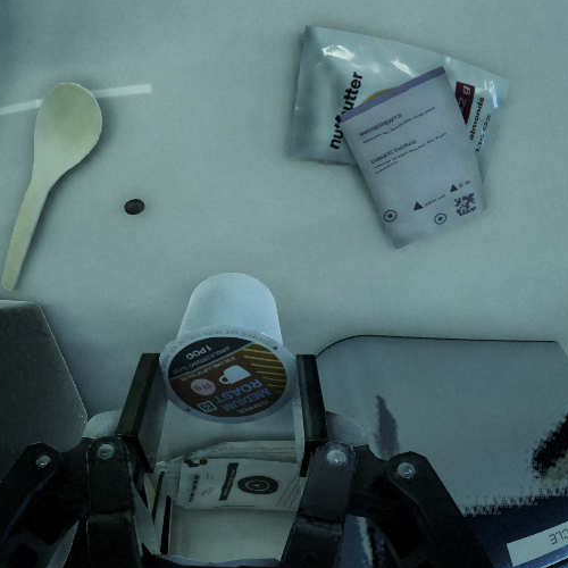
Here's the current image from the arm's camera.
Any idea how far the cream utensil at [57, 120] is from the packets at [334, 89]?

approximately 5.3 inches

Along the viewing direction, how far away is the coffee pod at [249, 361]?

approximately 4.8 inches

the camera and the spot at [420, 508] less than 1 inch apart? (yes/no)

no

Please tell me the depth of the cream utensil at [57, 120] as seen from the camera.

approximately 5.9 inches

Say the depth of the spot at [419, 220].

approximately 7.5 inches

What's the distance from my viewpoint to the packets at [334, 89]?

approximately 5.9 inches

What's the camera's distance to the spot at [164, 109]?

approximately 6.2 inches

hey which is further back, the spot at [6, 144] or the spot at [40, 215]

the spot at [40, 215]

